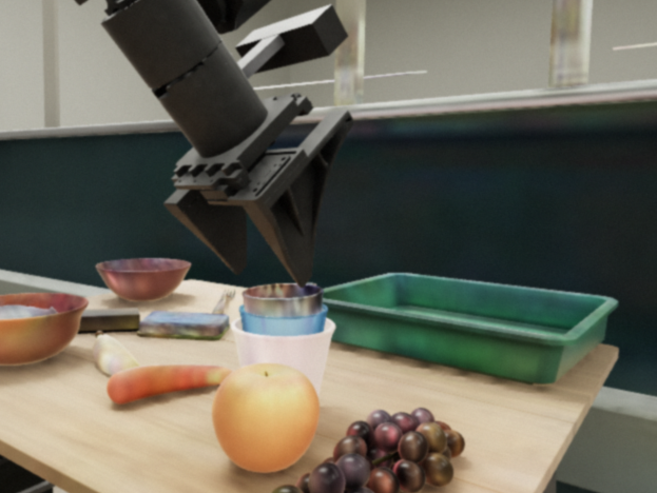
Q: depth of the green plastic tray at x=532, y=336
A: 57.7 cm
Q: Distance, the blue grey sponge at x=173, y=328 to pixel x=257, y=373?
A: 36.1 cm
Q: Tell me the depth offset from the orange carrot at x=130, y=385 to the blue grey sponge at x=173, y=328.
A: 22.9 cm
Q: How far does pixel x=391, y=245 lie from the point of view of this shot?
A: 107.5 cm
Q: Give me the range from the camera to pixel x=524, y=396.
A: 56.9 cm
Q: What's the depth of the orange yellow apple at x=253, y=405 in this frame?
A: 38.2 cm
Q: Estimate the camera's range to pixel x=121, y=164.
A: 146.7 cm
Q: From the camera, how far is pixel x=257, y=373?
A: 41.5 cm
